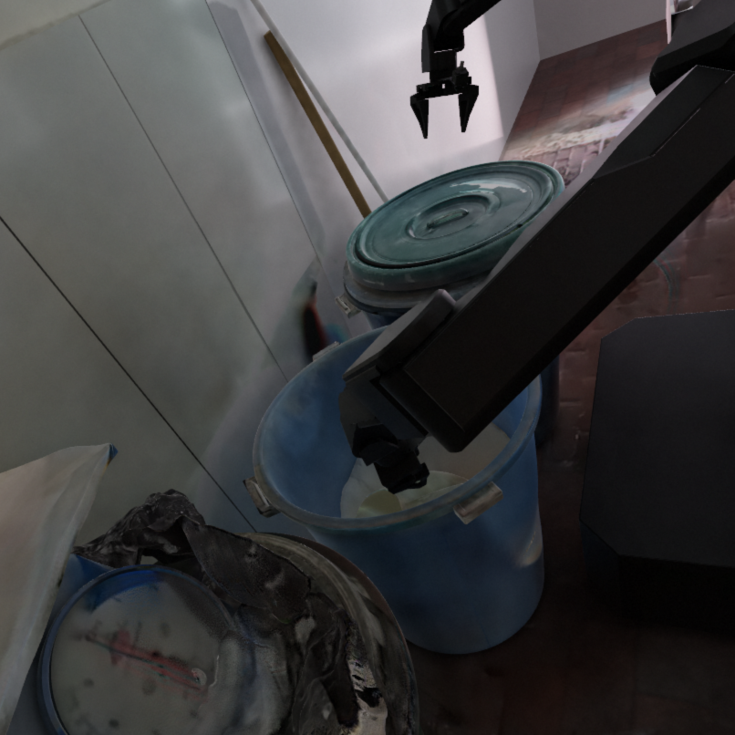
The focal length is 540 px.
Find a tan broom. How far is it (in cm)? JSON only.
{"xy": [288, 67], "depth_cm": 112.5}
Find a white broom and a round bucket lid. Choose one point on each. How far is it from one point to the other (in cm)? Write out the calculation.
White broom: at (303, 71), depth ≈ 111.3 cm
Round bucket lid: at (451, 220), depth ≈ 110.2 cm
Gap across the image ≈ 43.5 cm
Depth gap = 111.3 − 110.2 = 1.1 cm
Total distance = √(gap across the image² + depth gap²) = √(43.5² + 1.1²) = 43.5 cm
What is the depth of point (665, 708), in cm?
88.2
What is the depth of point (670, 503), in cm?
85.9
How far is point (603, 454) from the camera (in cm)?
97.0
